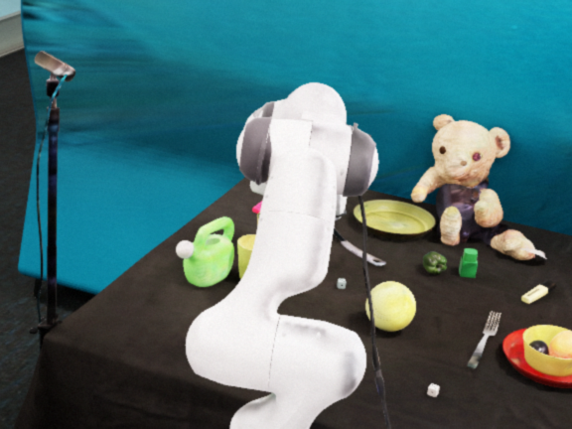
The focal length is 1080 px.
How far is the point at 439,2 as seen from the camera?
2.41 metres

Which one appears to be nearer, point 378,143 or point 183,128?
point 378,143

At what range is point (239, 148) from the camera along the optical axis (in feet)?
5.43

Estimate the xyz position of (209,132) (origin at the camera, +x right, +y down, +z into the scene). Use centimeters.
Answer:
(-19.9, -21.2, 279.2)

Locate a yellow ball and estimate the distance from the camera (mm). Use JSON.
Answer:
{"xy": [386, 302], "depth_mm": 1982}

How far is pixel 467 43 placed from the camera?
242.1 centimetres

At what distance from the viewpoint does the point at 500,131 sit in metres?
2.46

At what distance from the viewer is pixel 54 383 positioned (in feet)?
6.38

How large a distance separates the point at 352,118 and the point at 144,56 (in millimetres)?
559

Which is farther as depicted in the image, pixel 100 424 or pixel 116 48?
pixel 116 48

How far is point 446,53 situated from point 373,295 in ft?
2.32

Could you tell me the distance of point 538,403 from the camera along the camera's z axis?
1.86 m

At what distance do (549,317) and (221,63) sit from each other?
1027mm

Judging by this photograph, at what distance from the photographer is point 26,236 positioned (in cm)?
306.3

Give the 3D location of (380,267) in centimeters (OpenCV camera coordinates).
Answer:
(20.0, 11.2, 228.0)

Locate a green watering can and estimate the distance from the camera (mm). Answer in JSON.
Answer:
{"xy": [206, 249], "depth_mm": 2097}

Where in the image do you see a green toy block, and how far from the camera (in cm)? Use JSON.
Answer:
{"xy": [471, 263], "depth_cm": 226.0}

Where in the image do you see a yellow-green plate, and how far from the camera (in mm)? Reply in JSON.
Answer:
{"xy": [399, 216], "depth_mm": 2528}

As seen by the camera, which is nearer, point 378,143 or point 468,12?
point 468,12

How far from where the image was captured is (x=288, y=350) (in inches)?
58.21

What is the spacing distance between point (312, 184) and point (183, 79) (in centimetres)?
126.1

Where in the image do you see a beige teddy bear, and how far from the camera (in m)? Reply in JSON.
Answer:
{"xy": [461, 219], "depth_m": 2.381}
